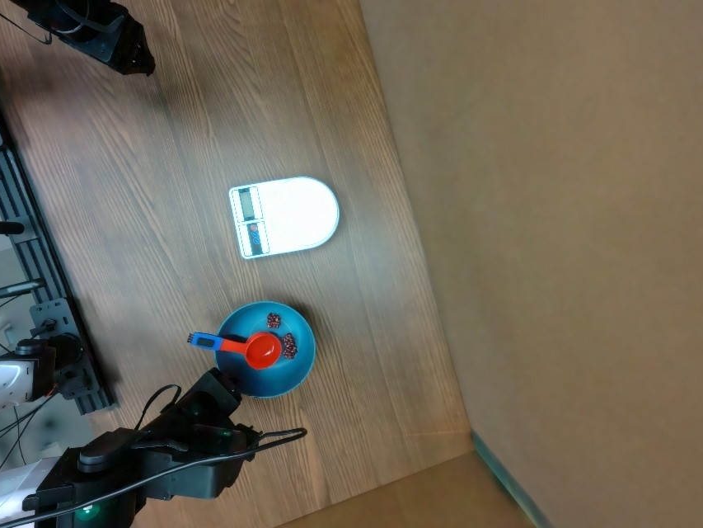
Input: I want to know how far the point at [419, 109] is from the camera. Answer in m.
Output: 0.555 meters
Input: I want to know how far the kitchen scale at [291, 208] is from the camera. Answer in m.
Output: 0.658 meters
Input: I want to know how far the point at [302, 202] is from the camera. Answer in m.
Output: 0.660 meters
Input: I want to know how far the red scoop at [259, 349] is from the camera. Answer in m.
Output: 0.585 meters
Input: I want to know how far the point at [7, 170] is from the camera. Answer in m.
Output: 0.609 meters
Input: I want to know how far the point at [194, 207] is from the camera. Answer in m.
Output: 0.671 meters
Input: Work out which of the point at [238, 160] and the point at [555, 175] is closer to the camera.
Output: the point at [555, 175]
